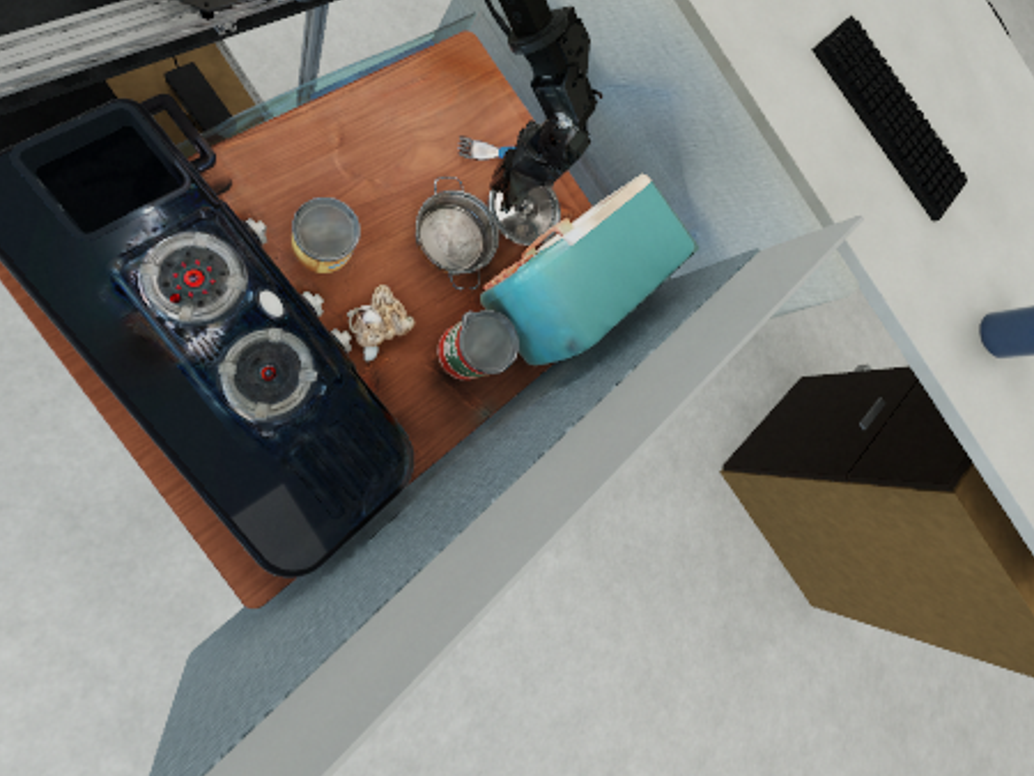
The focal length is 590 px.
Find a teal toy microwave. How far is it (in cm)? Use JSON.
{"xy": [550, 292], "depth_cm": 56.1}
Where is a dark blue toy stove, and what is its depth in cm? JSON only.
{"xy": [95, 272], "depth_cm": 51.9}
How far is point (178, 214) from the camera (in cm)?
55.3
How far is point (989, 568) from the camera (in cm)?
109.3
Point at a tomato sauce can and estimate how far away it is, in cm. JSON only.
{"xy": [479, 343], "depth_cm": 60.5}
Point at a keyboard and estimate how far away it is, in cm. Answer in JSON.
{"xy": [922, 143], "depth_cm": 99.4}
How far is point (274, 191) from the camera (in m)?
0.633
